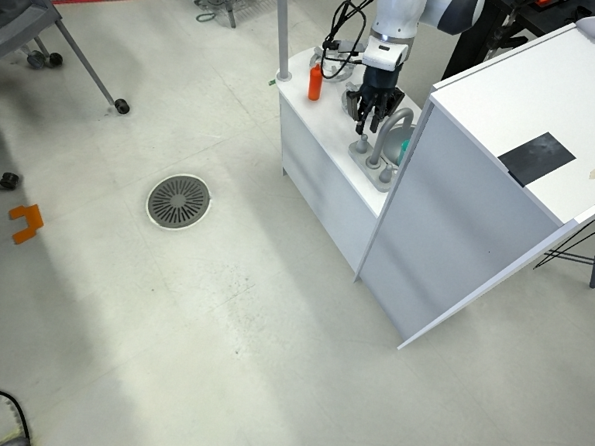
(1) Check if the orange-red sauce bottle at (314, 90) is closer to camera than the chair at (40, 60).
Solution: yes
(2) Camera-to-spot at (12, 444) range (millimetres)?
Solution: It's about 1004 millimeters away.
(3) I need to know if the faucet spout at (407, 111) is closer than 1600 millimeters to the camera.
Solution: yes
